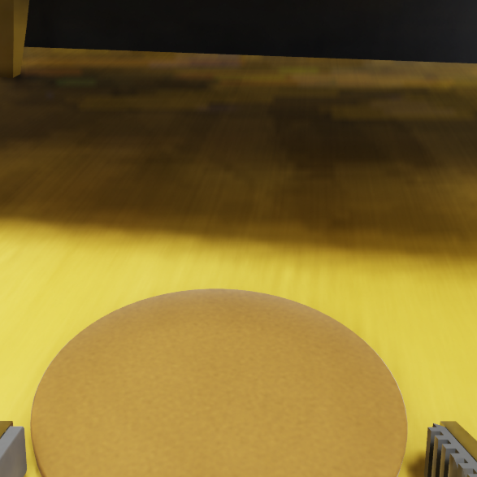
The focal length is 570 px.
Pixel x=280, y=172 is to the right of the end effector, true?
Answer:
Yes
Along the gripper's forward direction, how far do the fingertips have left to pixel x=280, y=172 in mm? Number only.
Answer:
176
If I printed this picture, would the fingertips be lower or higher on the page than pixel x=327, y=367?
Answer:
Lower
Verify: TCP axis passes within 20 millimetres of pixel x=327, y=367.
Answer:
No
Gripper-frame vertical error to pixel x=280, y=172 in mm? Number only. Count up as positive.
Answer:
60
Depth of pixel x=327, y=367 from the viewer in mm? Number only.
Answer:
159
